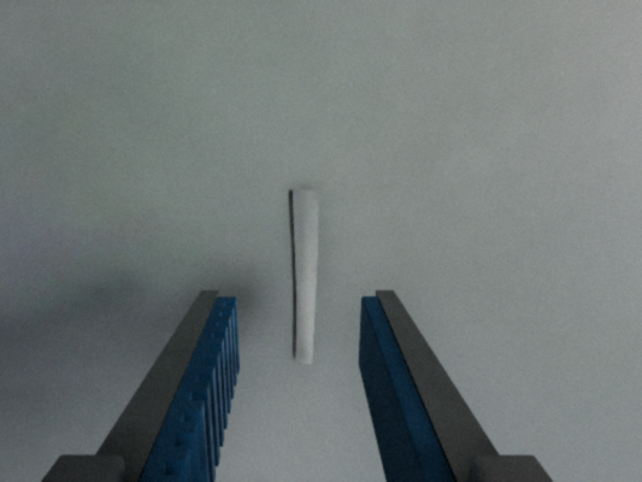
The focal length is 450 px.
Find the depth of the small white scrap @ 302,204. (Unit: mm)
111 millimetres
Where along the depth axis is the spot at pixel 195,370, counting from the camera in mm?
62 millimetres
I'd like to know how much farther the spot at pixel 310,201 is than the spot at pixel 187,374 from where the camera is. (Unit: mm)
50 millimetres
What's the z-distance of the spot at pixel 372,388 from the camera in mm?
75 millimetres
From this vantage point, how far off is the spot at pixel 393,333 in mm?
74 millimetres
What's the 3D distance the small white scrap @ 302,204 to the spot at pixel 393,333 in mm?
48 millimetres
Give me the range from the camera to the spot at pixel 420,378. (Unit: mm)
61 millimetres
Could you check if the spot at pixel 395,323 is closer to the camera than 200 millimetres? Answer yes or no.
Yes
